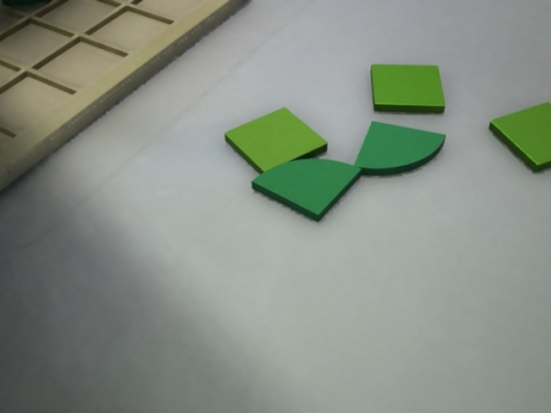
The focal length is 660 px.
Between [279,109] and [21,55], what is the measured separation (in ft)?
0.363

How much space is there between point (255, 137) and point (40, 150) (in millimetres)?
74

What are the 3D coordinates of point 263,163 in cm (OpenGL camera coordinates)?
(-0.4, 1.4, -22.0)

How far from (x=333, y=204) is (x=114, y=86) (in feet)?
0.320

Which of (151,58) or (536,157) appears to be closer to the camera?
(536,157)

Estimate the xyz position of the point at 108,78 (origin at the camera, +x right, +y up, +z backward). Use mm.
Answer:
(-64, 49, -249)

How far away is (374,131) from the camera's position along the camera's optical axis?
231mm

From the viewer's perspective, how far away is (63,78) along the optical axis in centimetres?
25.4

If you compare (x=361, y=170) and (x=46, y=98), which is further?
(x=46, y=98)

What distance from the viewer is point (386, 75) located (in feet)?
0.836

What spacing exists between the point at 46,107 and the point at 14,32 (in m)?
0.059

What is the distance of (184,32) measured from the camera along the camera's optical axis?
0.892 feet

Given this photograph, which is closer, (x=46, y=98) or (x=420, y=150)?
(x=420, y=150)

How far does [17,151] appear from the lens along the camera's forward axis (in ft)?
0.723

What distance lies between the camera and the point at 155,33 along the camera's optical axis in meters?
0.276

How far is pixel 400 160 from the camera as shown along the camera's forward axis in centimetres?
22.0

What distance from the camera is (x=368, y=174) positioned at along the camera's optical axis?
220 mm
